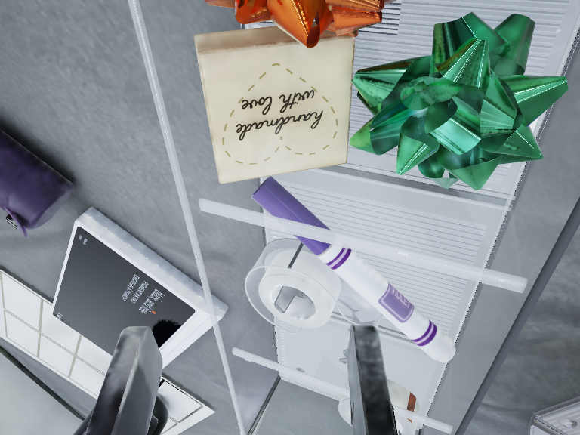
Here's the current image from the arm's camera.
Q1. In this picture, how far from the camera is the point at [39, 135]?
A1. Close to 27.3cm.

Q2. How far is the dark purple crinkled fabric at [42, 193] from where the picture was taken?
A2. It's about 26.4cm away.

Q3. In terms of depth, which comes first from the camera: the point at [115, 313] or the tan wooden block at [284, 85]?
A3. The closer one is the tan wooden block at [284, 85].

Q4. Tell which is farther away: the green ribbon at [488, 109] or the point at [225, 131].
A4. The point at [225, 131] is further.

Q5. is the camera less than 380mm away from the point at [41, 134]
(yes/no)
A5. yes

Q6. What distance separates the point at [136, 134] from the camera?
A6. It's roughly 24.0cm from the lens.

